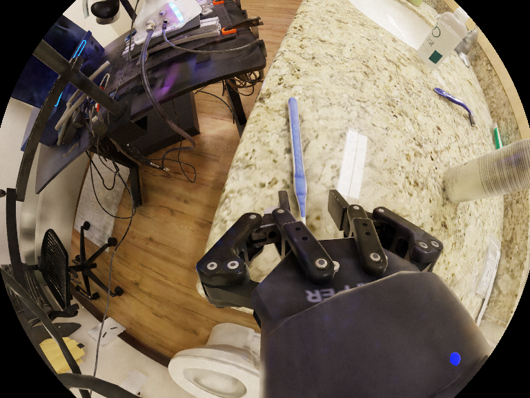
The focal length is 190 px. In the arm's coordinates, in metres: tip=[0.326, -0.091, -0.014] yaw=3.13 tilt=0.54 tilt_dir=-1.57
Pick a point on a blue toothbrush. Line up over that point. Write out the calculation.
Blue toothbrush: at (292, 102)
Spot straight below the gripper: (305, 200)
Offset right in the picture: about -0.005 m
Offset up in the picture: about 0.110 m
Picture right, in the arm's axes = (cos(yaw), sin(yaw)) = (cos(3.13), sin(3.13)) = (-1.000, 0.012)
Picture up, in the arm's axes = (-sin(yaw), cos(yaw)) = (-0.012, -1.000)
Move = offset right * picture right + offset up * picture up = -0.005 * (-1.000, 0.012) + 0.110 * (-0.012, -1.000) = (0.004, -0.110) m
New position = tip + move = (0.326, -0.091) + (0.004, -0.110) = (0.330, -0.201) m
Length of the move = sqrt(0.004^2 + (-0.110)^2) = 0.110 m
Already lined up (within 0.02 m)? 0.110 >= 0.02, so no
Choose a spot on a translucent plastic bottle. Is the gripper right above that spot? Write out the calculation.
Translucent plastic bottle: at (428, 61)
Spot straight below the gripper: (305, 200)
Offset right in the picture: about 0.294 m
Offset up in the picture: about 0.265 m
Picture right, in the arm's axes = (cos(yaw), sin(yaw)) = (cos(3.13), sin(3.13)) = (-1.000, 0.012)
Picture up, in the arm's axes = (-sin(yaw), cos(yaw)) = (-0.012, -1.000)
Move = offset right * picture right + offset up * picture up = 0.294 * (-1.000, 0.012) + 0.265 * (-0.012, -1.000) = (-0.297, -0.261) m
New position = tip + move = (0.326, -0.091) + (-0.297, -0.261) = (0.029, -0.352) m
Length of the move = sqrt((-0.297)^2 + (-0.261)^2) = 0.395 m
Lined up (within 0.02 m)? 0.395 >= 0.02, so no
